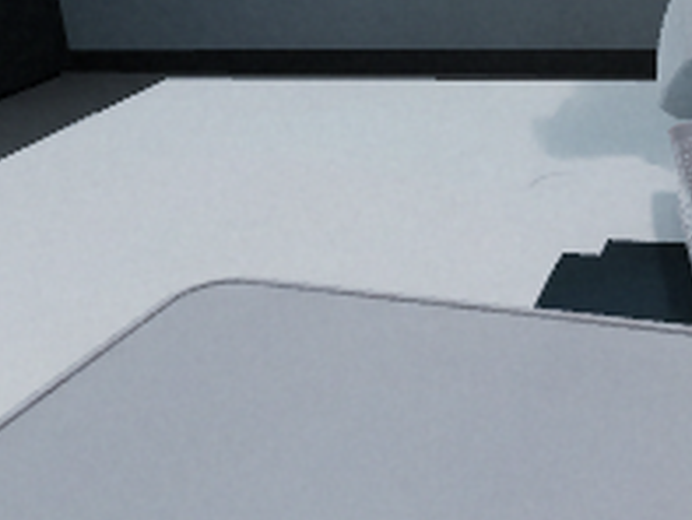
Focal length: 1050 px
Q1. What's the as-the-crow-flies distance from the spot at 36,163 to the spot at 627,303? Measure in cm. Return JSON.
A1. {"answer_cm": 58.7}

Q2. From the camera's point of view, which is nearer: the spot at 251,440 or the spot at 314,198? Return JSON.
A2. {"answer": "spot at 251,440"}

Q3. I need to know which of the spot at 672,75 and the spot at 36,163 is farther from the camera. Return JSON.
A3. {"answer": "spot at 36,163"}

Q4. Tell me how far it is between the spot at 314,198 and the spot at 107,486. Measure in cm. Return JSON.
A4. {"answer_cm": 52.6}

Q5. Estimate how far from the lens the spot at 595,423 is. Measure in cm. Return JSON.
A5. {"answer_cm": 26.5}

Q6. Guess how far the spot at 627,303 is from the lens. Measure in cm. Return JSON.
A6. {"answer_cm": 57.6}

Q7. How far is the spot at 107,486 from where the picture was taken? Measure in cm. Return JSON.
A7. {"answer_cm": 27.5}

